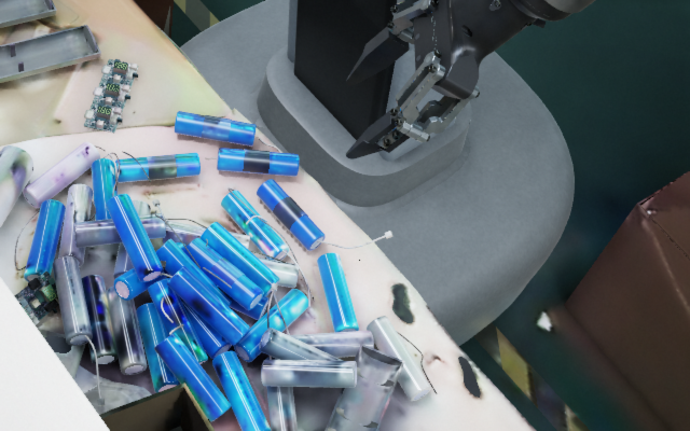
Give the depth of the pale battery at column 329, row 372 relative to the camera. Roughly 73.1 centimeters
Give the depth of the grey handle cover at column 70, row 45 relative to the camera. Roughly 90.5 centimeters
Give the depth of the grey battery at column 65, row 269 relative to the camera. Roughly 76.0 centimeters
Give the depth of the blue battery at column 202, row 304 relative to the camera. Roughly 75.0 centimeters
